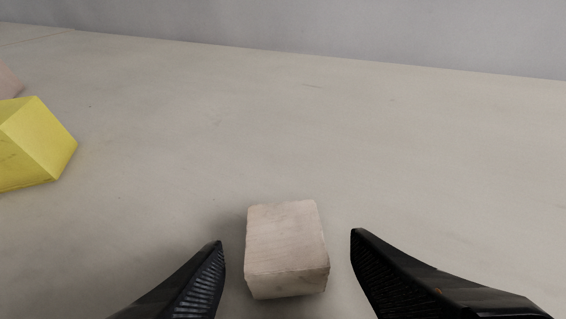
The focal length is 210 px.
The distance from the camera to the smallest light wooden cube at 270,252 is 0.104 m.
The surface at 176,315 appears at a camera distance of 0.064 m.
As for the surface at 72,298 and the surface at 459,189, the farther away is the surface at 459,189.
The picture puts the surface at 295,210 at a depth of 0.121 m.
